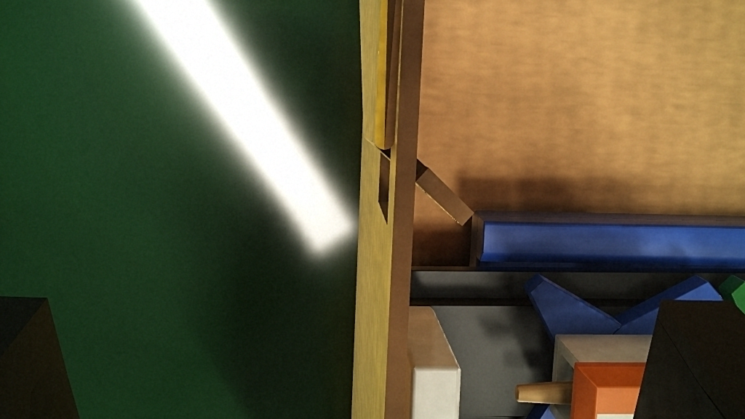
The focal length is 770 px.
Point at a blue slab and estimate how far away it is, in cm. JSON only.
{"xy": [699, 238], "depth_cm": 17.8}
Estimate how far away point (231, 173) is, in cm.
18.7
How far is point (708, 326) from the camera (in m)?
0.071
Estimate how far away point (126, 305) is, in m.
0.191
